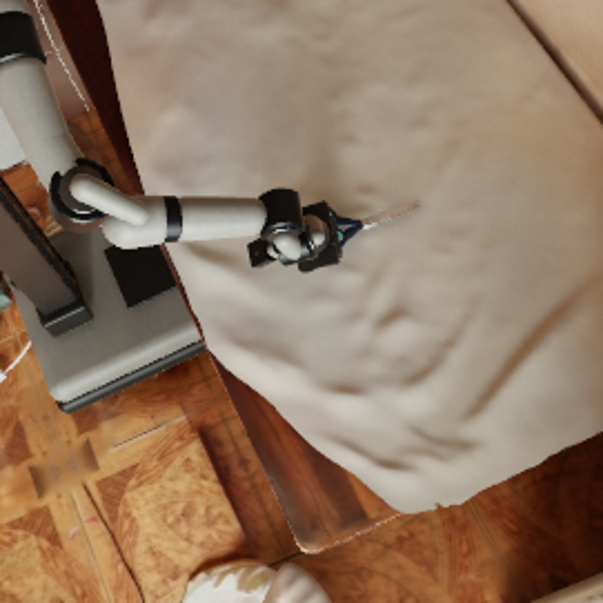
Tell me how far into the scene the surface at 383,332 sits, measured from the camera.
I'd say 1.36 m.
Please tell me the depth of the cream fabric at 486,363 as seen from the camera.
1.34 m, roughly.
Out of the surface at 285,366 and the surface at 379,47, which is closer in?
The surface at 285,366 is nearer.
